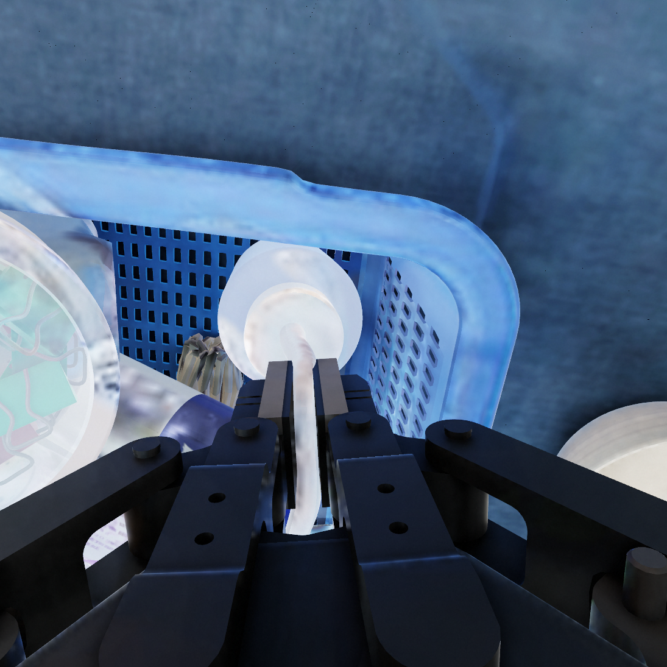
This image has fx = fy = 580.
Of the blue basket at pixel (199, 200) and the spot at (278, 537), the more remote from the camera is the blue basket at pixel (199, 200).
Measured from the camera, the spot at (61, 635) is 2.7 in away.
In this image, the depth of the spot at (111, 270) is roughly 8.6 in.
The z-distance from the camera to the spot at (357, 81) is 9.4 in.
